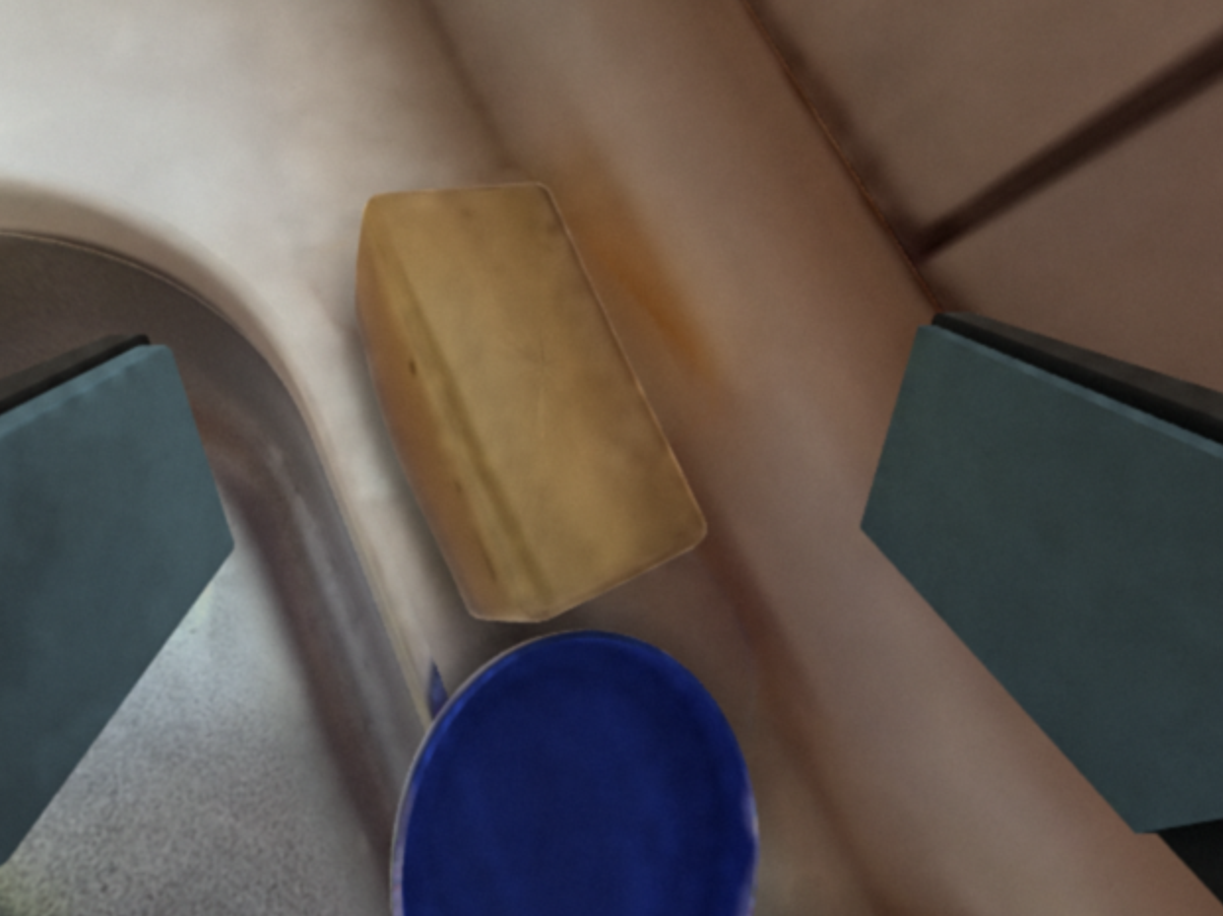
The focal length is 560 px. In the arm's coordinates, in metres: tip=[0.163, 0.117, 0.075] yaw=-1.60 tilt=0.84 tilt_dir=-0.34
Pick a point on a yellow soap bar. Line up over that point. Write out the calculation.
Yellow soap bar: pixel (509, 316)
Going straight down, the gripper lands at: (466, 512)
Offset right in the picture ≈ 0.007 m
Offset up in the picture ≈ 0.040 m
Picture right, in the arm's axes = (cos(yaw), sin(yaw)) = (cos(-1.60), sin(-1.60)) = (-0.029, -1.000)
Picture up, in the arm's axes = (-sin(yaw), cos(yaw)) = (1.000, -0.029)
Move = offset right · picture right + offset up · picture up = 0.007 · (-0.029, -1.000) + 0.040 · (1.000, -0.029) = (0.040, -0.008) m
Target = tip + move = (0.163, 0.117) + (0.040, -0.008) = (0.203, 0.109) m
Distance to move = √(0.040² + (-0.008)²) = 0.041 m
Already lined up (within 0.02 m)? 0.041 ≥ 0.02, so no
